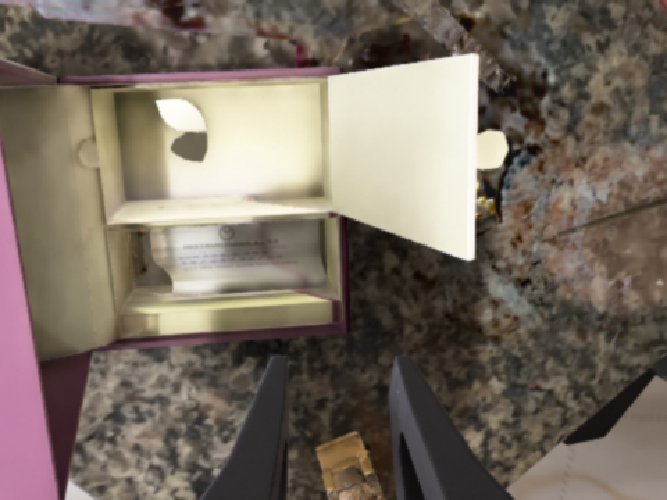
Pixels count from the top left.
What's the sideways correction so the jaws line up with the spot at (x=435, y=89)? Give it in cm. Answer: From here, 2.9 centimeters to the right.
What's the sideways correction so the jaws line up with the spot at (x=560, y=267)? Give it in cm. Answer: From here, 12.5 centimeters to the right.
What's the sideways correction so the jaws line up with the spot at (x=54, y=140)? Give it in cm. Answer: From here, 10.0 centimeters to the left.
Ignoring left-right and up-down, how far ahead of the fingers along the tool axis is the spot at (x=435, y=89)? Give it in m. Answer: Estimated 0.075 meters.
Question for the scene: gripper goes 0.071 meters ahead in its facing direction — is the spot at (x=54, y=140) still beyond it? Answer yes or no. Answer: Yes.
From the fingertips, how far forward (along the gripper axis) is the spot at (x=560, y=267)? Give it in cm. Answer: 15.0 centimeters along the approach axis.
